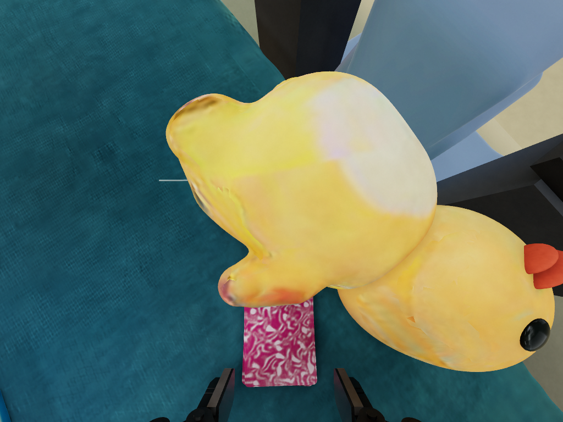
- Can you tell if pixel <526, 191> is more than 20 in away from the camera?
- nope
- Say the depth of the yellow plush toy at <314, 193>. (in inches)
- 3.2 in
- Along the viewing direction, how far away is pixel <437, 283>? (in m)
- 0.088 m
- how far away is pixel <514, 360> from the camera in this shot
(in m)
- 0.087 m
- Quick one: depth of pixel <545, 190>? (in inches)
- 7.6 in
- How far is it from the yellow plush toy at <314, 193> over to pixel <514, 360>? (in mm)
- 111 mm
